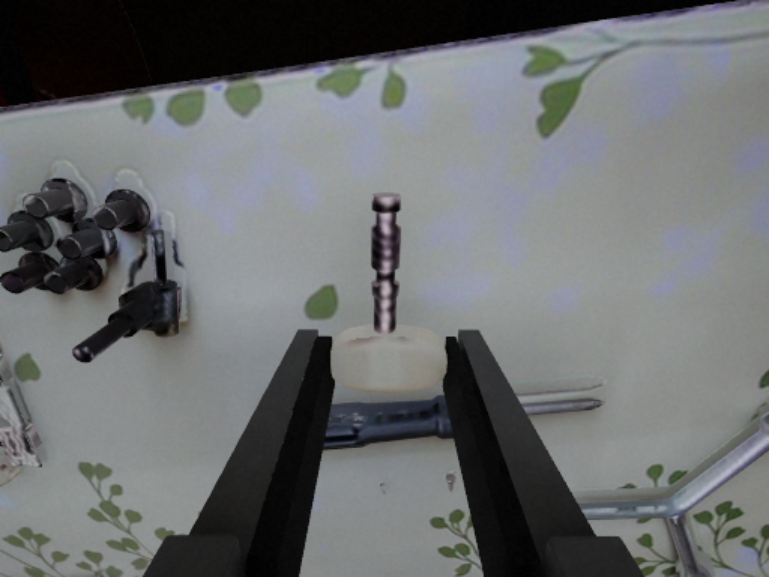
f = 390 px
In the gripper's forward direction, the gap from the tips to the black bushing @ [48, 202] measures 5 cm.
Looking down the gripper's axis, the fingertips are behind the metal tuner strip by 6 cm.
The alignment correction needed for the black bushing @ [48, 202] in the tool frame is 10 cm left and 2 cm up.
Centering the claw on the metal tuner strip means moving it 15 cm left and 6 cm down.
